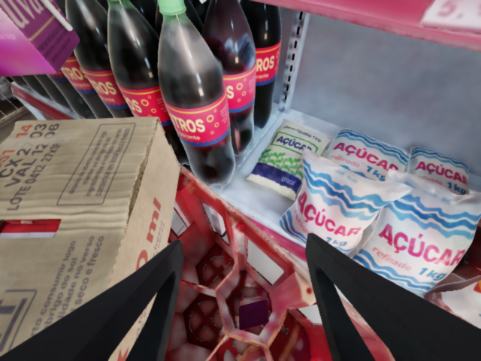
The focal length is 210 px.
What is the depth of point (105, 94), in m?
0.40
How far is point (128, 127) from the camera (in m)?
0.23
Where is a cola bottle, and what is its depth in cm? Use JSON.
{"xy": [210, 124], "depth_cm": 33.0}
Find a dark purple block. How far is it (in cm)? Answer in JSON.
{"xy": [256, 315], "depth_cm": 39.5}
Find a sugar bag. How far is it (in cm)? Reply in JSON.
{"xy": [286, 151], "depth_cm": 48.5}
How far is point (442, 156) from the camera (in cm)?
46.3
